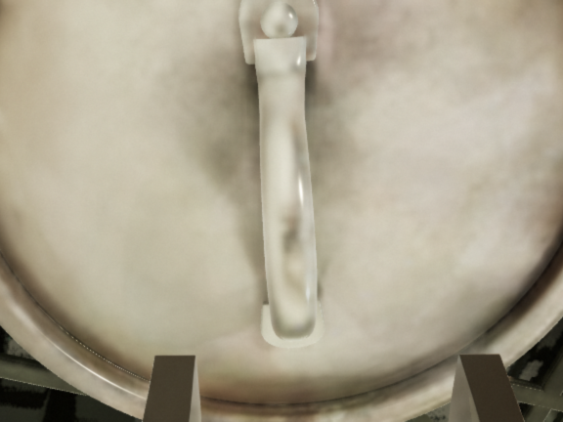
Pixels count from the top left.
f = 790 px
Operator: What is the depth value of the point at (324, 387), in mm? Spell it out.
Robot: two hundred sixty millimetres
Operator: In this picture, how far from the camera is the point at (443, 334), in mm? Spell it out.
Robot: two hundred fifty millimetres
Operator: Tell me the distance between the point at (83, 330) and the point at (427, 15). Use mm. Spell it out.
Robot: one hundred forty millimetres
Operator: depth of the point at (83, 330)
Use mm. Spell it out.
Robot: two hundred forty-seven millimetres
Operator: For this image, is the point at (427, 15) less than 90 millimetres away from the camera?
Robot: no
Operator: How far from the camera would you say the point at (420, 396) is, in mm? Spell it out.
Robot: two hundred fifty-seven millimetres
